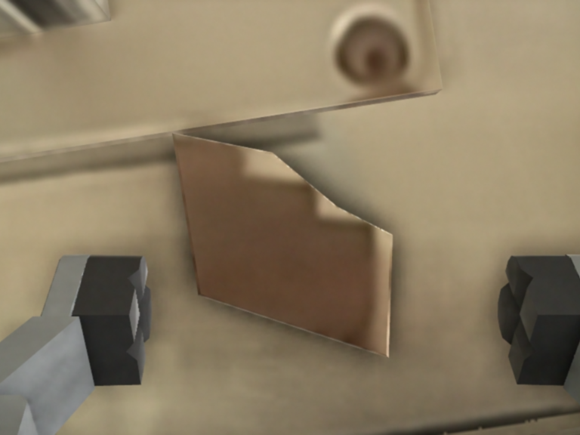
Question: Less than 9 cm from the camera: is that where the spot at pixel [218, 201] is? Return a boolean.
Answer: false

Question: Let me know the depth of the brown block located at [253, 263]. Tell me briefly.
Answer: 14.7 cm.

Question: What's the camera's distance to the spot at pixel [112, 309]? Tell me briefly.
Answer: It's 12.6 cm away.

